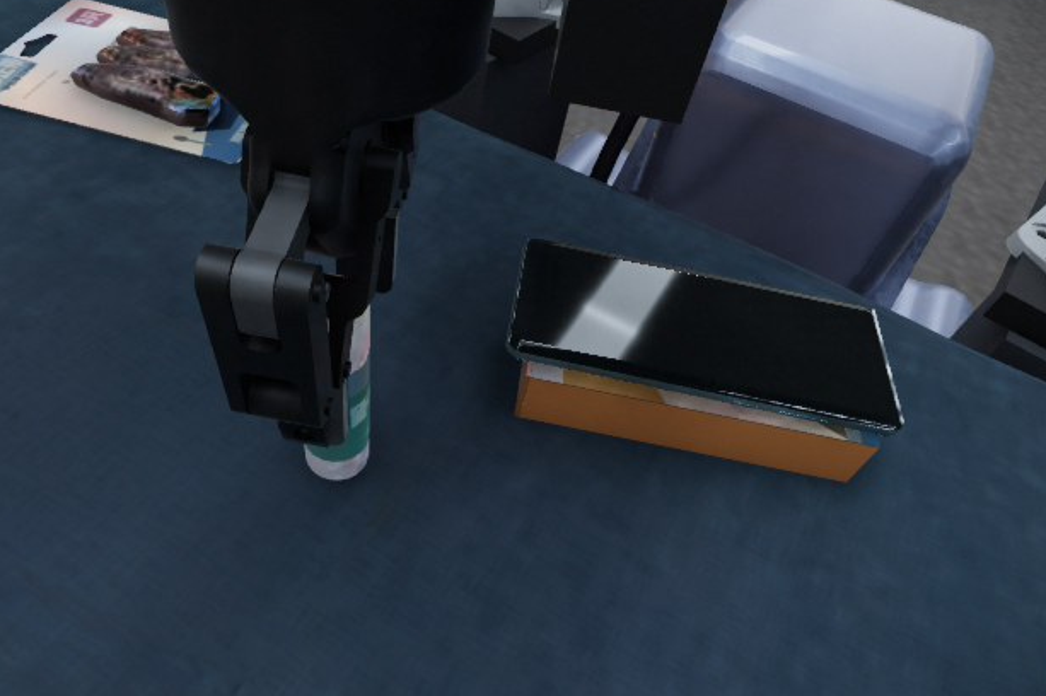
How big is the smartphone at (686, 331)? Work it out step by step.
Real span ≈ 16.6 cm
Endpoints: (513, 295), (890, 374)
Span in the image = √((890 - 513)² + (374 - 295)²) = 385 px
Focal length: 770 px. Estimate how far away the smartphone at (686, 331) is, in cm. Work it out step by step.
Distance from the camera = focal length × real span / span in the image = 770 × 16.6 / 385 = 33.2 cm
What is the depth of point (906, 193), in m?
0.53
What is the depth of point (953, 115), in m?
0.51
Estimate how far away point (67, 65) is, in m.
0.46
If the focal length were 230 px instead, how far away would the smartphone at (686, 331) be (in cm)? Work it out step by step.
Distance from the camera = focal length × real span / span in the image = 230 × 16.6 / 385 = 9.9 cm
